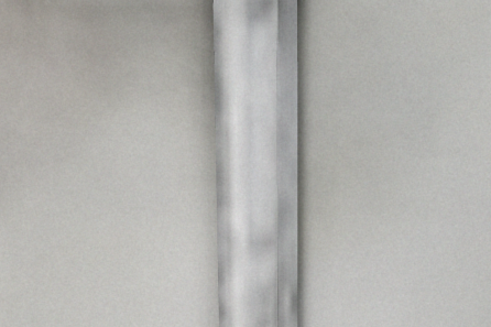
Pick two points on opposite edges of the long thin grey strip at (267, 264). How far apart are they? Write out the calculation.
Physical size ≈ 1.2 cm
Opposite edges: (217, 264), (296, 264)
Apparent size = 296 - 217 = 79 px
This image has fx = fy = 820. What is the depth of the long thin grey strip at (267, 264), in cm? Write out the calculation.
Distance from the camera = focal length · physical size / apparent size = 820 · 1.2 / 79 = 12.5 cm
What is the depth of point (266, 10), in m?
0.114
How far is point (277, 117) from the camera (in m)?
0.122
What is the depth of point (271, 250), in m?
0.125
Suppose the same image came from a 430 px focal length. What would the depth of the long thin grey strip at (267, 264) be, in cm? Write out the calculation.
Distance from the camera = focal length · physical size / apparent size = 430 · 1.2 / 79 = 6.5 cm
